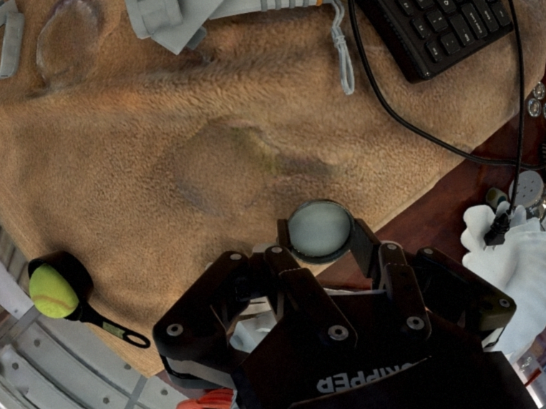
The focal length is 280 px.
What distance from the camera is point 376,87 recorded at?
0.17 metres

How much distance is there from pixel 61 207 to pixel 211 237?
0.18 m

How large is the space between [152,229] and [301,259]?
0.14m

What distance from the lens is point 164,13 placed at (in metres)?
0.11

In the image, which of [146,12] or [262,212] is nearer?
[146,12]

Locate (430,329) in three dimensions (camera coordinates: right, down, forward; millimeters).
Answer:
(48, 38, 68)

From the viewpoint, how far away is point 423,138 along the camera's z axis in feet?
0.61

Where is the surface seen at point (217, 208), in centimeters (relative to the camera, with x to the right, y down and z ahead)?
(-4.5, 0.3, 22.2)

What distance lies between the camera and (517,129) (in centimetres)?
18.4

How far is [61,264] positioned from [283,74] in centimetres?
28.1

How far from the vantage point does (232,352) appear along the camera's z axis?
0.251 feet

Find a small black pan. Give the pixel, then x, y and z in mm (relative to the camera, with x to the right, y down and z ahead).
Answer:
(75,277), at (-209, 77, 233)

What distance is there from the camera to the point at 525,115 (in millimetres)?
178

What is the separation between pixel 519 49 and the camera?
5.56 inches

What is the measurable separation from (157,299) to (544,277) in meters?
0.41

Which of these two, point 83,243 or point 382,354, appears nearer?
point 382,354

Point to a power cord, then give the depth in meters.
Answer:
(494, 240), 0.202 meters

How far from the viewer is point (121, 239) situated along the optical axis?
24.1cm

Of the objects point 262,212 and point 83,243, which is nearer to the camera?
point 262,212
